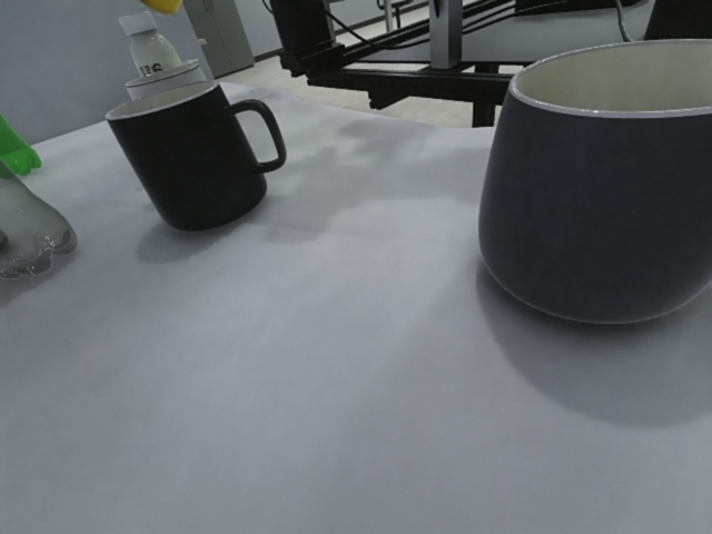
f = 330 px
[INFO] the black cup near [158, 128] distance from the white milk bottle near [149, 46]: 31 cm
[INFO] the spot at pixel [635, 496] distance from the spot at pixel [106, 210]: 43 cm
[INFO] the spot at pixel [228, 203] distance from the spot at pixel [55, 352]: 14 cm
